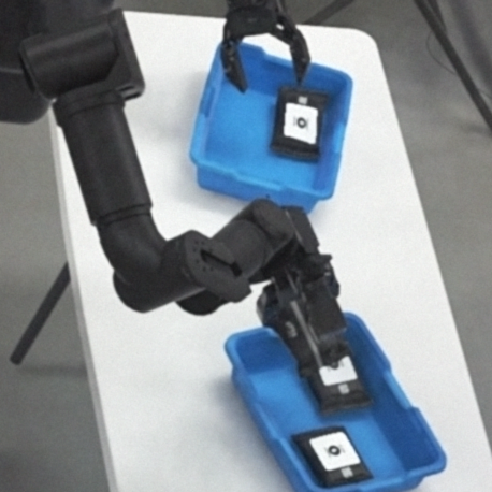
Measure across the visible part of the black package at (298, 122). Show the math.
True span ≈ 8.0 cm
Edges: (274, 119), (322, 126)
Span in the image = √((322 - 274)² + (126 - 119)²) = 49 px
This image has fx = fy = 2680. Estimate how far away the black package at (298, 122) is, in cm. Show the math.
Depth = focal length × true span / span in the image = 2680 × 8.0 / 49 = 437.6 cm
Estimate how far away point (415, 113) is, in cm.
578.4
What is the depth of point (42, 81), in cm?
343.9
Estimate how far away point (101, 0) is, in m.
3.525
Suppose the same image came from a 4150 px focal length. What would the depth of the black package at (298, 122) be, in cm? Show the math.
Depth = focal length × true span / span in the image = 4150 × 8.0 / 49 = 677.6 cm
